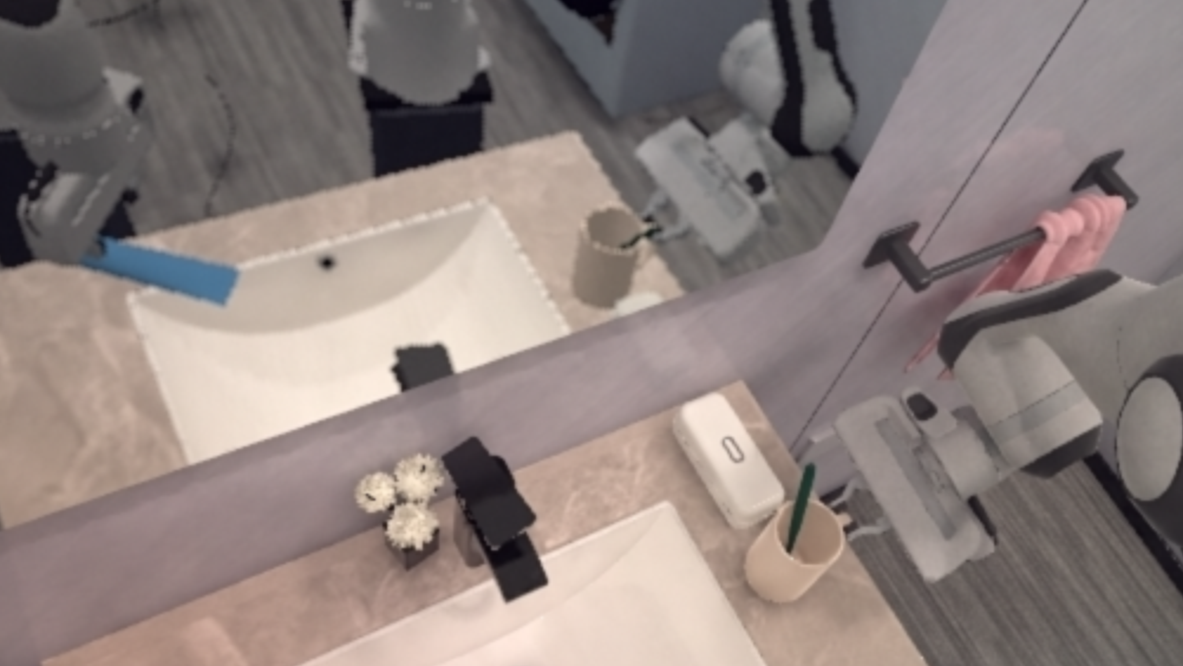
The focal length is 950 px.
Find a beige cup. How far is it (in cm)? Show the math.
Pixel: (780, 567)
Edges: (765, 526), (826, 571)
Size in the image = sqrt((826 - 765)**2 + (571 - 526)**2) = 76 px
True size ~ 7.6 cm
Distance = focal length * true size / size in the image = 950 * 7.6 / 76 = 95.0 cm
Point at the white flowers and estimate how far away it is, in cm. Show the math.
Pixel: (407, 520)
Edges: (394, 473), (425, 542)
Size in the image = sqrt((425 - 394)**2 + (542 - 473)**2) = 76 px
True size ~ 7.2 cm
Distance = focal length * true size / size in the image = 950 * 7.2 / 76 = 90.0 cm
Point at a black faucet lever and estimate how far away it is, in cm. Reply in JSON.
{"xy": [485, 490], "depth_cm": 85.8}
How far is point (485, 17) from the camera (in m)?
0.50
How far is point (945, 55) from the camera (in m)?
0.80
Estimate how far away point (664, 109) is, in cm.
63.6
